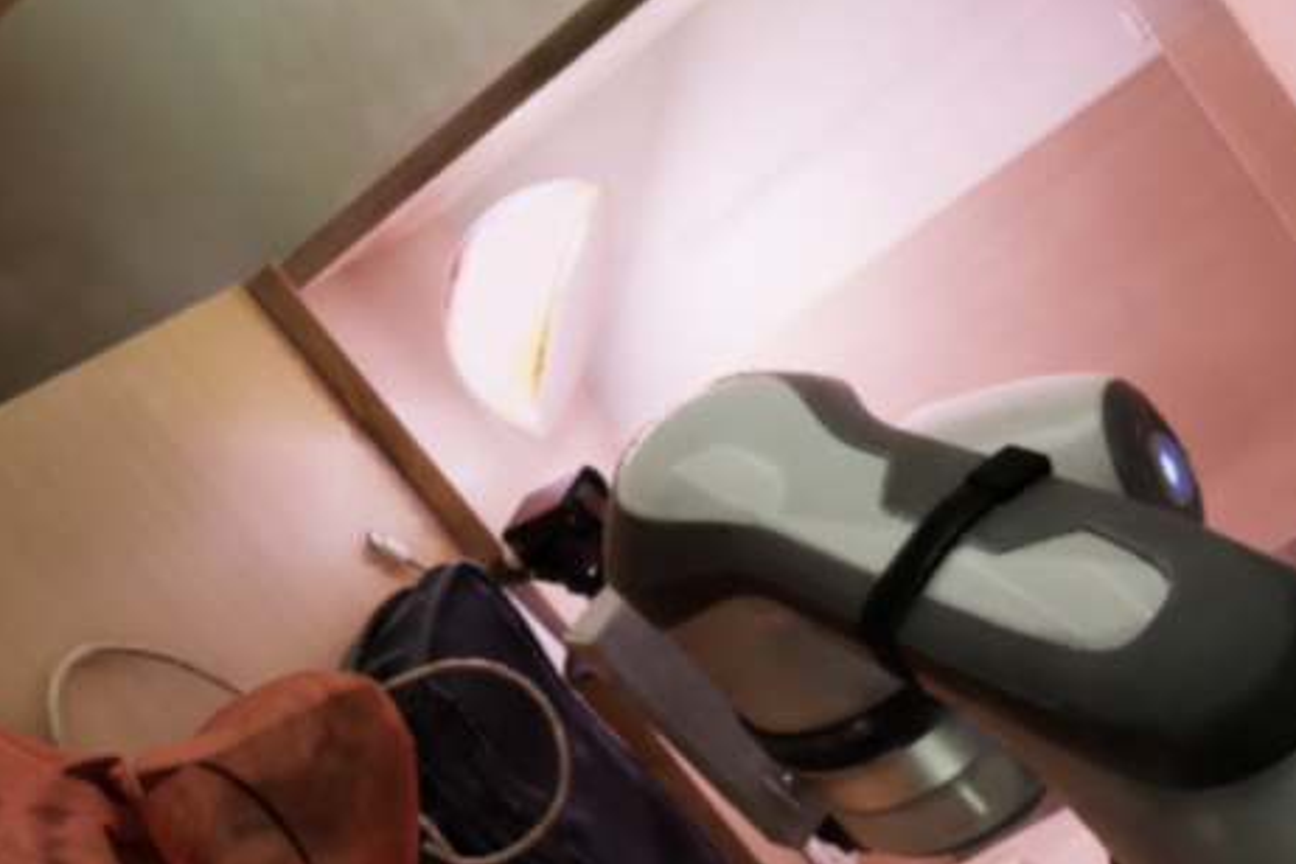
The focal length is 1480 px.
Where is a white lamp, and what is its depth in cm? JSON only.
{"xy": [506, 352], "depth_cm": 79.2}
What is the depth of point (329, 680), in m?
0.420
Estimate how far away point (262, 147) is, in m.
1.048
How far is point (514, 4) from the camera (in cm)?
98.2
